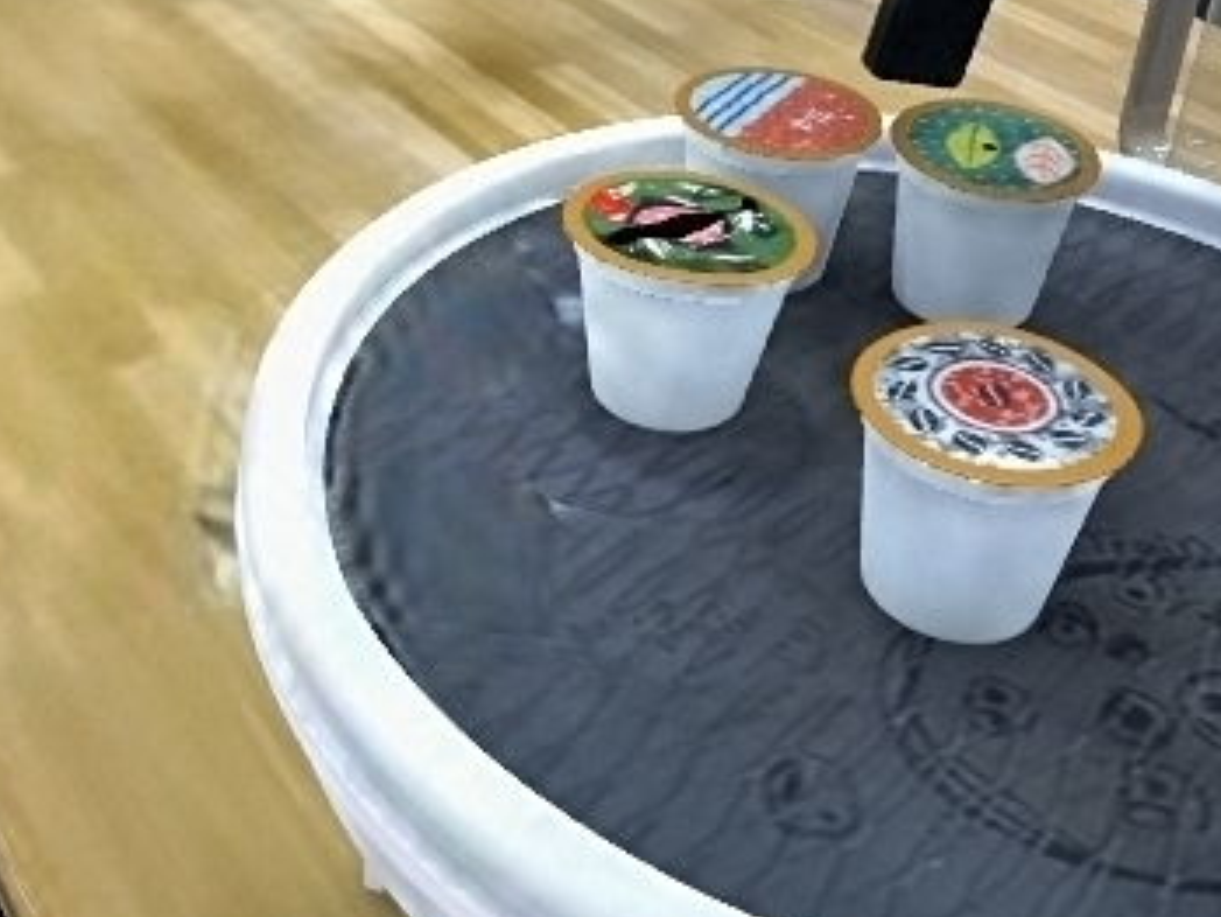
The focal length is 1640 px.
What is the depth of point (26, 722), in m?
0.528
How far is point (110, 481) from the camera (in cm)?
63.4
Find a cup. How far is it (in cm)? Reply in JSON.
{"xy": [974, 554], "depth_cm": 29.2}
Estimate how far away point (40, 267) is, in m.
0.765
